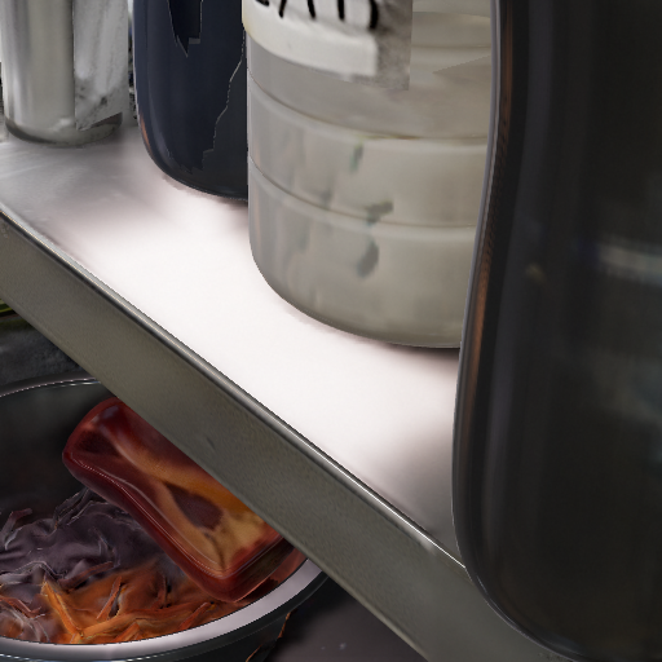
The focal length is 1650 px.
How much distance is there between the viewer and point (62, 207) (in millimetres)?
513

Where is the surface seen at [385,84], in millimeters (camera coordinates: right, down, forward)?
(13, -59, 395)

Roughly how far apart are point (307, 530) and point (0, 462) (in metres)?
0.524

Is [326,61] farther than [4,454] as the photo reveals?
No

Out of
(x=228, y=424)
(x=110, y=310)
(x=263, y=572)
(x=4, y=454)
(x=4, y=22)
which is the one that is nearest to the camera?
(x=228, y=424)

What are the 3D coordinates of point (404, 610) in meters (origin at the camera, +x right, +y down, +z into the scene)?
(0.017, 0.067, 0.394)

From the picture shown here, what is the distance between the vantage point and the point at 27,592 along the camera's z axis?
86.4 cm

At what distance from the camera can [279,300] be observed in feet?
1.525

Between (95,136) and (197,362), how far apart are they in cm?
14.4

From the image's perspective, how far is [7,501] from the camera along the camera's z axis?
0.919m

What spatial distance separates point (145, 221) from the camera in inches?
19.91

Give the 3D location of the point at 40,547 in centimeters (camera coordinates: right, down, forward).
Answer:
(-15.7, 11.7, 89.5)

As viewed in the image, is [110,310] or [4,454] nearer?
[110,310]

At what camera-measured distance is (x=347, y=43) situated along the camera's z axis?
0.395 m

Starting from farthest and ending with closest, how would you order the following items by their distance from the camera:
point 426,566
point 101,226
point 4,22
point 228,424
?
point 4,22
point 101,226
point 228,424
point 426,566

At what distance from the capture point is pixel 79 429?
2.997ft

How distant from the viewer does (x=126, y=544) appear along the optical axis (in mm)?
892

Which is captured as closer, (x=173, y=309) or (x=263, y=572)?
(x=173, y=309)

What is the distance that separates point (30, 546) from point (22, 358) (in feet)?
0.399

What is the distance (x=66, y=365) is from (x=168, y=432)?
52.9 cm

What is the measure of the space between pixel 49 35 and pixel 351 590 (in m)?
0.221

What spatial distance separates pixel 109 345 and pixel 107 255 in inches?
1.07

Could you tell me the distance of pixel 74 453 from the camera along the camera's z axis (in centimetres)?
90.3
